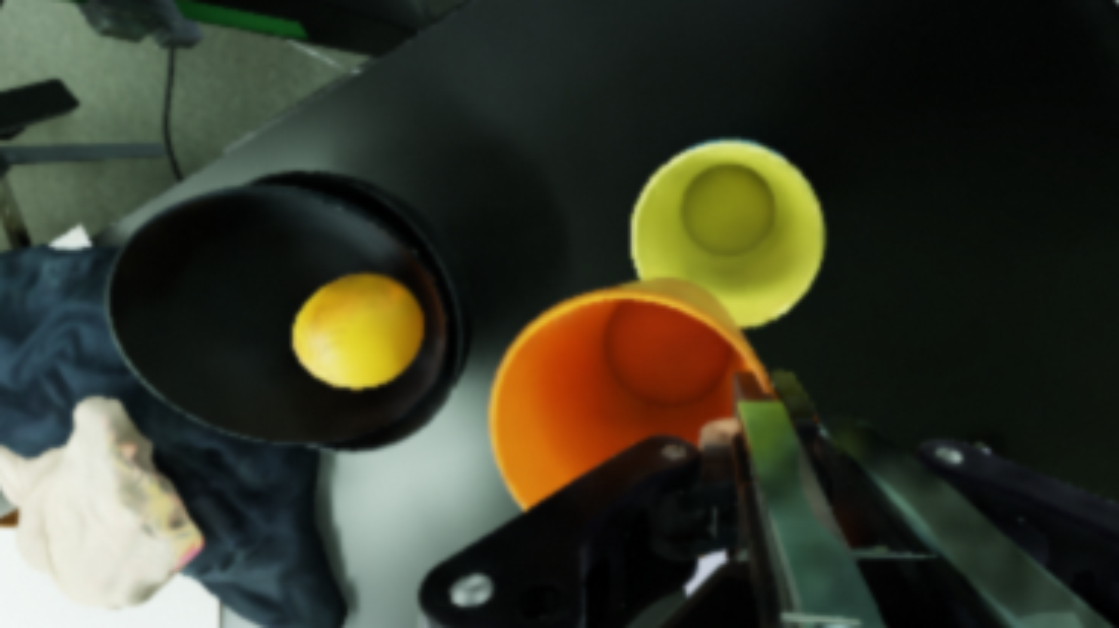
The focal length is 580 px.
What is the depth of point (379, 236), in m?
0.355
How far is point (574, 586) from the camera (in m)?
0.078
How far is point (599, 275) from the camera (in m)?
0.367
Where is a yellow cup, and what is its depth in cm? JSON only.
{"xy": [736, 202], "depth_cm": 30.9}
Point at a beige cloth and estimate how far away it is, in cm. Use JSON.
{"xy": [114, 559], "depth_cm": 35.3}
